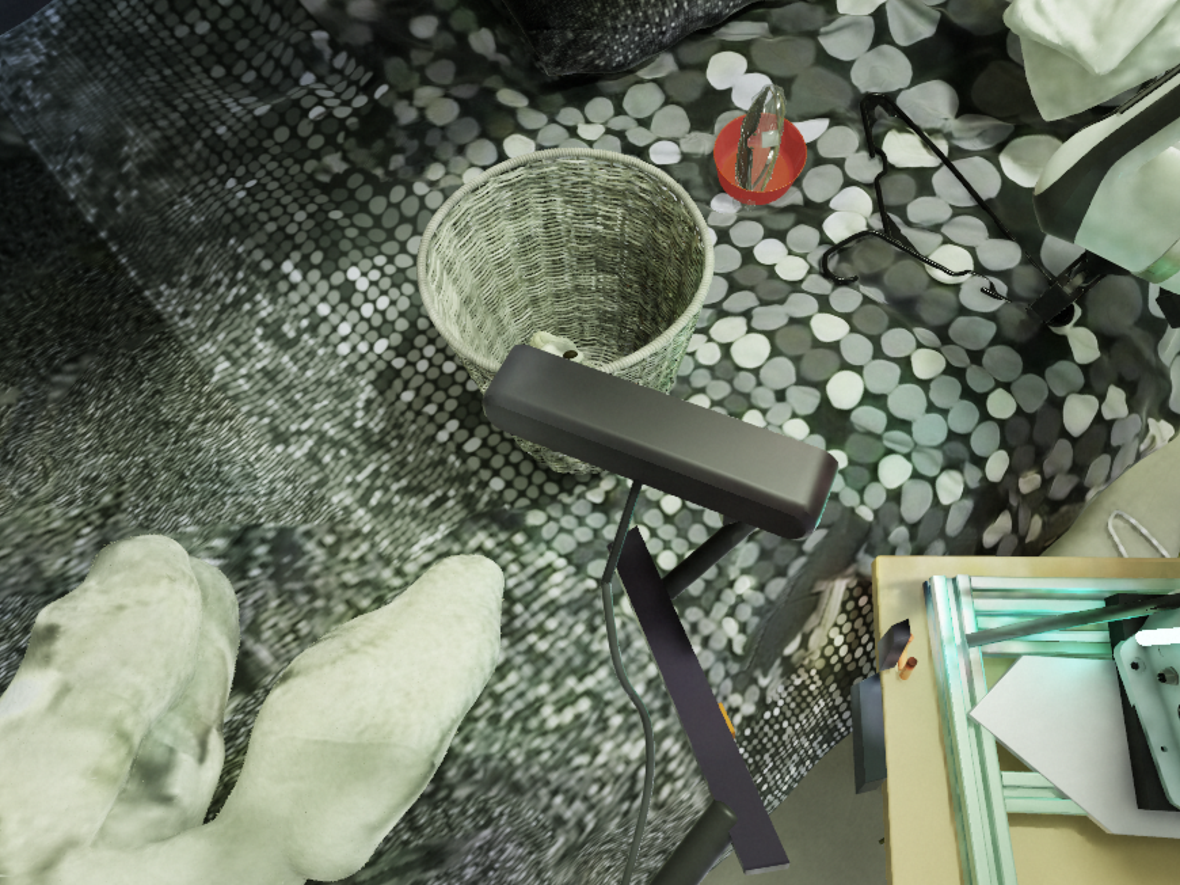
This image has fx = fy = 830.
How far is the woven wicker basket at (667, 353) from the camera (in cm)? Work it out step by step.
True span ~ 27.9 cm
Edges: (416, 272), (713, 270)
Apparent span = sqrt((713 - 416)**2 + (272 - 270)**2) = 297 px
Depth = focal length * true span / apparent span = 830 * 27.9 / 297 = 78.0 cm
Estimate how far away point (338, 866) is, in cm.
82.4
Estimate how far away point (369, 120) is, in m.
1.171
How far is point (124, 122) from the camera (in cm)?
121.1
